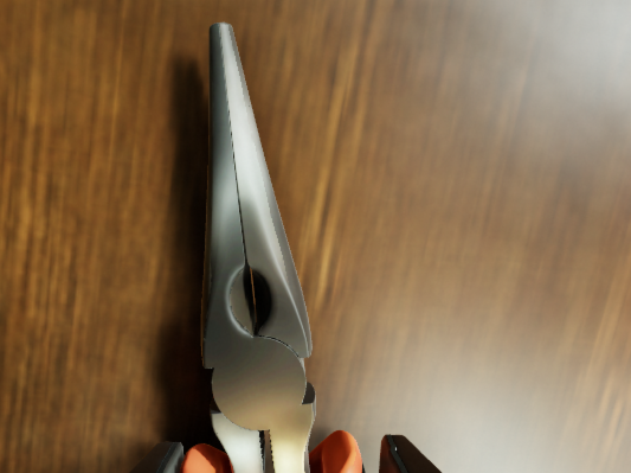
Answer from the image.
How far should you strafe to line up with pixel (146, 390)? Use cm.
2.7 centimetres to the left.

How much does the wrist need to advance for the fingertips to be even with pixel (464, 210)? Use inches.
0.9 inches.

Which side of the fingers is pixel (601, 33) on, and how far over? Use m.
0.063 metres to the right.

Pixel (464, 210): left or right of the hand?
Right.

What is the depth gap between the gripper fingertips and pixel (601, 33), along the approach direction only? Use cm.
3.0 centimetres.

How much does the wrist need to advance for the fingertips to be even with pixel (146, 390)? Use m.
0.011 metres.

